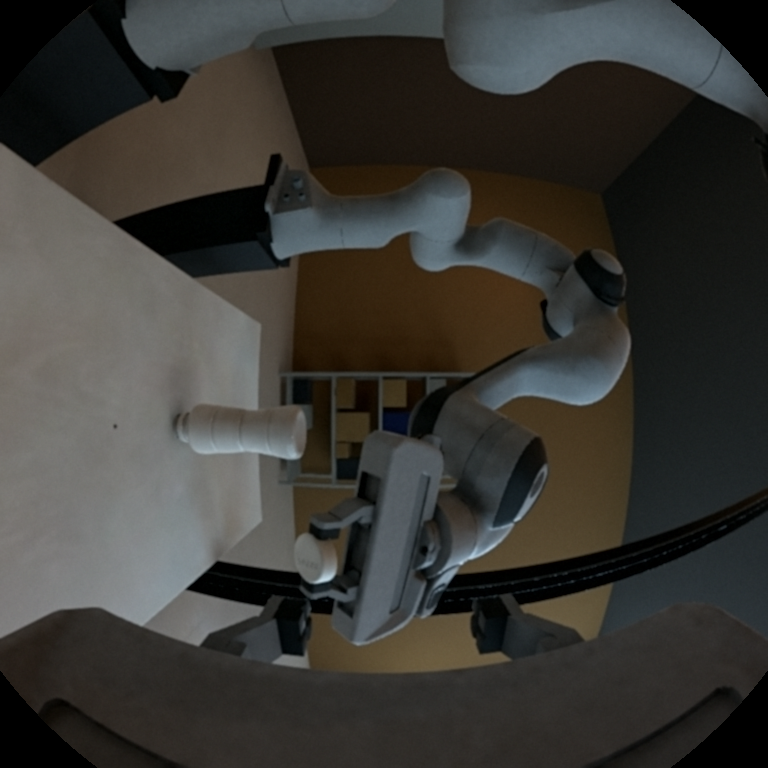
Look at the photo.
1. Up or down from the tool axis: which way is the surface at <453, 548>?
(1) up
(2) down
2
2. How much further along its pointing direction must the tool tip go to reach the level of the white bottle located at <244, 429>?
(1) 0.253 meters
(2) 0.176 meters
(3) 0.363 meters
1
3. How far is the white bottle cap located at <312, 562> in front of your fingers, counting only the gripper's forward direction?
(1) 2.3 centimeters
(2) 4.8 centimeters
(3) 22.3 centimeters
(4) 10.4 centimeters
4
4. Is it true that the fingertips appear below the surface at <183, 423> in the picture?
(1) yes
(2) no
1
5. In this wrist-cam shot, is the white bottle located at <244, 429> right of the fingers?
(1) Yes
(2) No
2
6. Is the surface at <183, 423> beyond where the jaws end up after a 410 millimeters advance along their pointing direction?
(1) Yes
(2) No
2
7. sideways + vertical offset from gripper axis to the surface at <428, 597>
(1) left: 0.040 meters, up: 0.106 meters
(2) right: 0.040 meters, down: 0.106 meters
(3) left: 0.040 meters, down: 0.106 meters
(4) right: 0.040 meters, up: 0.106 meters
2
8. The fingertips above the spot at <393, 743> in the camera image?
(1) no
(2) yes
2
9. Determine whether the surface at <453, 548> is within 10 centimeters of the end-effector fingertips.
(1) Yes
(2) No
2
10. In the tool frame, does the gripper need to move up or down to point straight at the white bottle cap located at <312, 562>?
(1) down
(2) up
1
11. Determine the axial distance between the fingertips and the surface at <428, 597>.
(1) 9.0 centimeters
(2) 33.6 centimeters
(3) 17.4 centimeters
3
